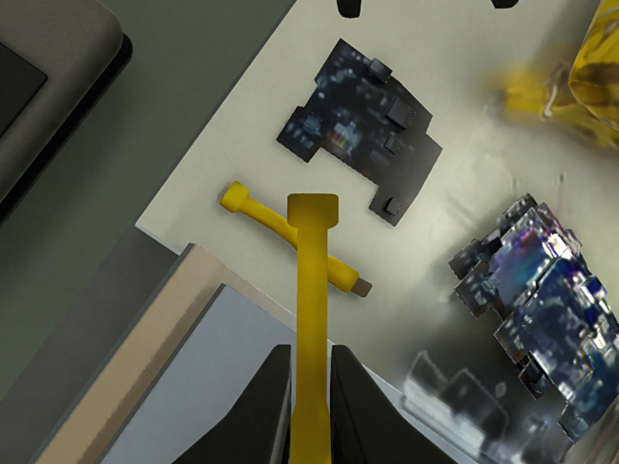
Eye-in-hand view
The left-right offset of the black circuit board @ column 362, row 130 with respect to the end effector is 2.1 centimeters right.
